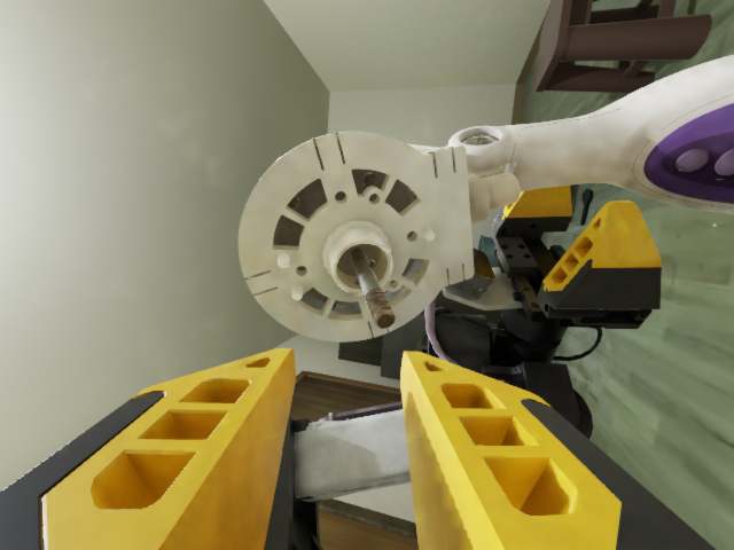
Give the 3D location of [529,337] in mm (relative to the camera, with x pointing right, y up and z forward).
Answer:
(147, -56, 276)

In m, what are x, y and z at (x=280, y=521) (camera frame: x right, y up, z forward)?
(-0.061, -0.173, 0.214)

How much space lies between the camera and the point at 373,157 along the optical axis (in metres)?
0.144

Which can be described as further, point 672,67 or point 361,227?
point 672,67

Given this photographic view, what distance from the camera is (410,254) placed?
173 millimetres

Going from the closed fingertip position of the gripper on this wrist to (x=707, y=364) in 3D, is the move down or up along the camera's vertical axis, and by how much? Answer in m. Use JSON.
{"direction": "down", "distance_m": 0.239}

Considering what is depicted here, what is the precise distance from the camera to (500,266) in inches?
11.45

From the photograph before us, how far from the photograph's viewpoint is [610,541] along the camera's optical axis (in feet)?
0.118

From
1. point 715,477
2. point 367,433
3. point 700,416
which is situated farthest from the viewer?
point 700,416

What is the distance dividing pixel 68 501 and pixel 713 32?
173.3cm

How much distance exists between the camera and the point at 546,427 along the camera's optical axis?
0.187ft

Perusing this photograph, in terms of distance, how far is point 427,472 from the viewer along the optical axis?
6.6cm

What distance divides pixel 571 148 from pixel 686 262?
124.8cm

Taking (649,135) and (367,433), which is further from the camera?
(367,433)

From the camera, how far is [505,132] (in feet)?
0.671

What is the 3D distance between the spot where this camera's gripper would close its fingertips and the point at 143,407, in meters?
0.052

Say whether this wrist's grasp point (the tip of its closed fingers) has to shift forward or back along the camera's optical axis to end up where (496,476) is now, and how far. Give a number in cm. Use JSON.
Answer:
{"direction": "back", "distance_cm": 4.4}

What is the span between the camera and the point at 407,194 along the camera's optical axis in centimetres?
17.2

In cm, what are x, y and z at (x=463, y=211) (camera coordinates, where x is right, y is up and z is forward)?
(5.3, 3.5, 16.7)

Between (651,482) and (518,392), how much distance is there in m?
1.556

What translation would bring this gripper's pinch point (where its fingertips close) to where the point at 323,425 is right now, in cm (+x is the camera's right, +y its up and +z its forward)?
(-3.1, -10.4, 17.1)

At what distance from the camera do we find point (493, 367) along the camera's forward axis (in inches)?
11.16

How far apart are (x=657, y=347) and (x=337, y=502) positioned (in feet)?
5.356

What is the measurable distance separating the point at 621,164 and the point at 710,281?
44.75 inches

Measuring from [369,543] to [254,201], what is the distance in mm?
1973

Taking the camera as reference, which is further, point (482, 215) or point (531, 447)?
point (482, 215)

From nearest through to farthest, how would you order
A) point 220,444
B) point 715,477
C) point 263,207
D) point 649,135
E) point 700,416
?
point 220,444, point 263,207, point 649,135, point 715,477, point 700,416
